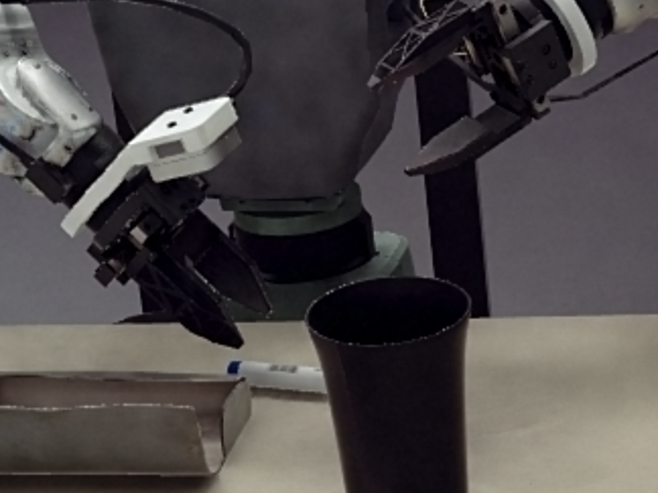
the grey glasses case near [102, 443] depth estimate = 155 cm
the black cup near [386, 364] distance from viewpoint = 143 cm
point [49, 356] camera range = 174 cm
